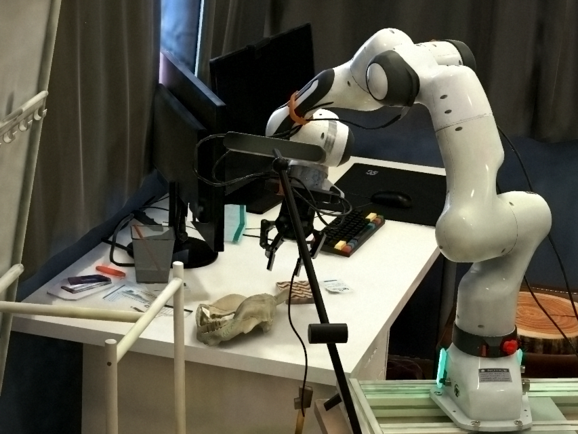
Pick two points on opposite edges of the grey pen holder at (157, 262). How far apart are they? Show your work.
Real size ≈ 13.8 cm
Edge pixels: (152, 225), (152, 283)
Size in pixels = 283 - 225 = 58 px
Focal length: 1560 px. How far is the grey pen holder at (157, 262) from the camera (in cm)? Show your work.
Depth = focal length * real size / size in pixels = 1560 * 13.8 / 58 = 371.2 cm
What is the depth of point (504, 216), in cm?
276.1
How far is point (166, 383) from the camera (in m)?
3.27
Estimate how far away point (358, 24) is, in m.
4.46
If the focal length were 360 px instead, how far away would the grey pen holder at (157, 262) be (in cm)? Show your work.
Depth = focal length * real size / size in pixels = 360 * 13.8 / 58 = 85.7 cm
